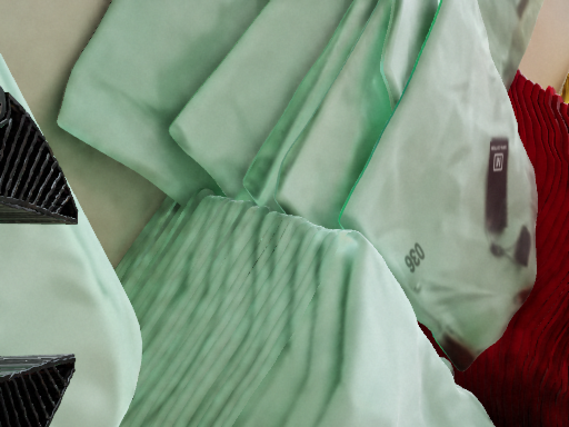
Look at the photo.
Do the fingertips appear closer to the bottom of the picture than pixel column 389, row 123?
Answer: yes
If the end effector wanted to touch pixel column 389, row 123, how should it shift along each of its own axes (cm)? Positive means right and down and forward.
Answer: 11.8, -13.2, 36.1
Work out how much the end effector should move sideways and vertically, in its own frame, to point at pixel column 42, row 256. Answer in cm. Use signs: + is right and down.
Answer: -4.9, -1.4
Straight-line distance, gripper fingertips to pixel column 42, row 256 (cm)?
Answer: 11.6
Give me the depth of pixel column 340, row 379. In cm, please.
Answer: 42.4
